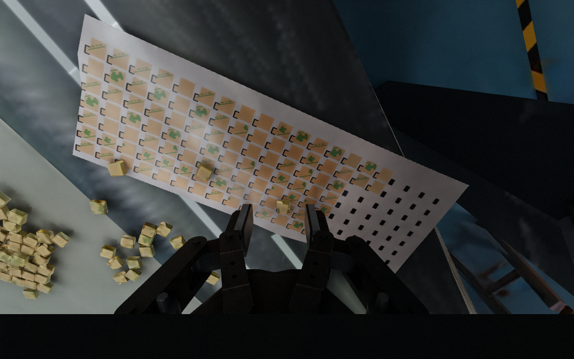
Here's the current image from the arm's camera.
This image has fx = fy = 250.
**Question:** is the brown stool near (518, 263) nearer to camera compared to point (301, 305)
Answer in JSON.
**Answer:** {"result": false}

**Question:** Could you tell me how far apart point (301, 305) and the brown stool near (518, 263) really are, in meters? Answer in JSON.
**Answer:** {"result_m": 1.164}

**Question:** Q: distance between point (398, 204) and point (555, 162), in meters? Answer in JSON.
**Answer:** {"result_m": 0.205}

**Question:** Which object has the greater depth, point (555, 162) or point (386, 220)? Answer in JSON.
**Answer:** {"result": "point (555, 162)"}

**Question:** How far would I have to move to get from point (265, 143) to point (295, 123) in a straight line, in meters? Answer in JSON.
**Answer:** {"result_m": 0.027}

